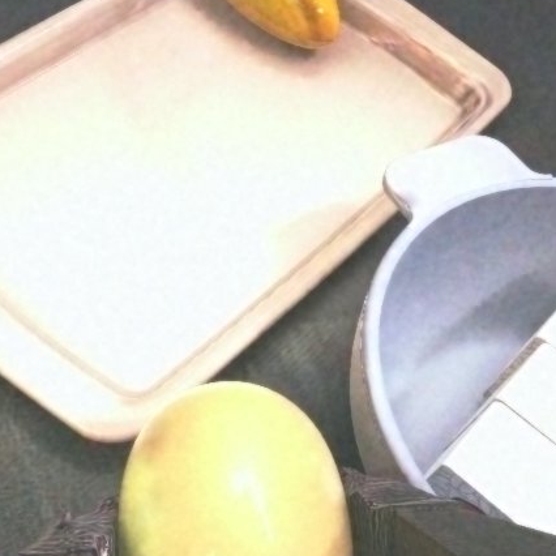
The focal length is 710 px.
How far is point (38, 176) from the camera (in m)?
0.246
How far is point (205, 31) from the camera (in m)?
0.292
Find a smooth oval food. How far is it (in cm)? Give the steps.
Location: (264, 514)
Opposite edges: (117, 536), (352, 536)
Size in pixels = 352 - 117 = 235 px
Actual size ≈ 4.0 cm
Depth = focal length * actual size / size in pixels = 710 * 4.0 / 235 = 12.1 cm
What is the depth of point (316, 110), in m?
0.273
